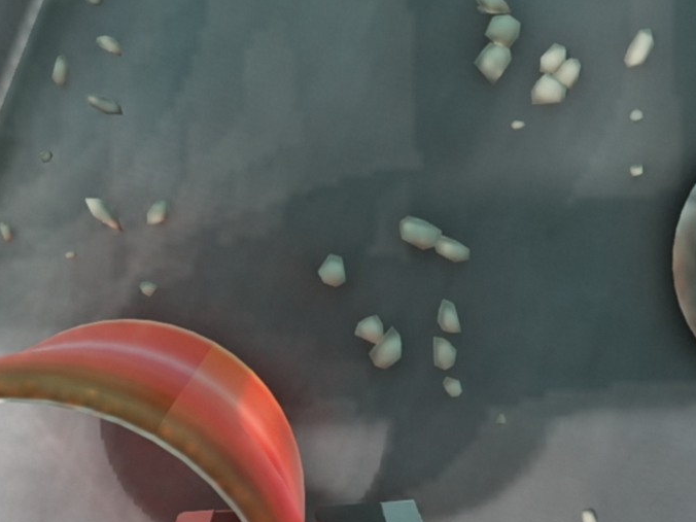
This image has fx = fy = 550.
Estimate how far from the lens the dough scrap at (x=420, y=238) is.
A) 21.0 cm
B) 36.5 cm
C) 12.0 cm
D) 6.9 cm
C)
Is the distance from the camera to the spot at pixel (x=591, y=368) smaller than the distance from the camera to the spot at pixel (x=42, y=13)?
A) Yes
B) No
B)
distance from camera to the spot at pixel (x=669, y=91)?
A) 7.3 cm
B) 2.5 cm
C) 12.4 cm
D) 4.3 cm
C)
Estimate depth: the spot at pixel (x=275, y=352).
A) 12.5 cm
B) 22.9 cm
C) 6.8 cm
A)
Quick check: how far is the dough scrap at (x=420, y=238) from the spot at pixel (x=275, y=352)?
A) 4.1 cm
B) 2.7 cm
A)
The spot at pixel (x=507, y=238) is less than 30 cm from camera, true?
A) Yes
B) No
A)
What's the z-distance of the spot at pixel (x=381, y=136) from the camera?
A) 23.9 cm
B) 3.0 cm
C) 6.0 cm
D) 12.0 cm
D)
